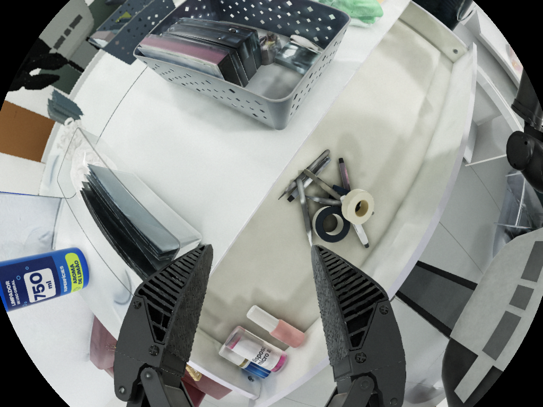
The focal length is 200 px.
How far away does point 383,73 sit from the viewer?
31.1cm

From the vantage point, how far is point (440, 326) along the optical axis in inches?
11.08

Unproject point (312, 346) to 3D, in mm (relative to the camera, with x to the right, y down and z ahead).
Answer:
(66, 232, 256)

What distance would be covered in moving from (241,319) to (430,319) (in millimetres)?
474

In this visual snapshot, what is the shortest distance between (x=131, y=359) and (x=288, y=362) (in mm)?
327

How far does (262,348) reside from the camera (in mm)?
277

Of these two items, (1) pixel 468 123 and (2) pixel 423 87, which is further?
(2) pixel 423 87

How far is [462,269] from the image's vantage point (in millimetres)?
1036

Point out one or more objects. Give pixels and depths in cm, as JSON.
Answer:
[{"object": "black case", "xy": [244, 49], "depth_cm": 14.2}, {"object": "blue cleaner bottle", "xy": [71, 277], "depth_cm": 16.5}, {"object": "grey perforated basket", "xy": [279, 84], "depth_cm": 18.7}, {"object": "cream tape roll", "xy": [351, 205], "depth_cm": 24.1}, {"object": "tweezers", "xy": [307, 218], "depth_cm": 30.5}]

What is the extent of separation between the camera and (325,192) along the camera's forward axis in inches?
12.45

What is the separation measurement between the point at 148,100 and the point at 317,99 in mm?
215

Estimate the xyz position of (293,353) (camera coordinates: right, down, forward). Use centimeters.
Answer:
(4.0, 27.0, 28.3)

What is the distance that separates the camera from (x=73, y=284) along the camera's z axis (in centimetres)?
16.8

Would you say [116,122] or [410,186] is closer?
[116,122]

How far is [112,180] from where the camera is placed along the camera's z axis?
0.142 m

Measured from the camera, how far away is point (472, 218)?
1.040 m

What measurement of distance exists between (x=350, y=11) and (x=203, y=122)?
26.0 centimetres
